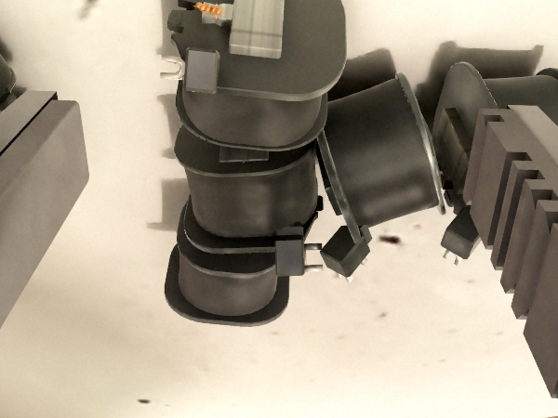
**Question:** Let me know the depth of point (302, 284).
a) 4 inches
b) 13 inches
c) 6 inches
d) 8 inches
**Answer:** d)

**Question:** Quick one: depth of point (112, 111)?
a) 6 inches
b) 3 inches
c) 2 inches
d) 11 inches
**Answer:** a)

**Question:** How far back from the lens is point (491, 209)?
a) 3 inches
b) 10 inches
c) 19 inches
d) 5 inches
**Answer:** a)

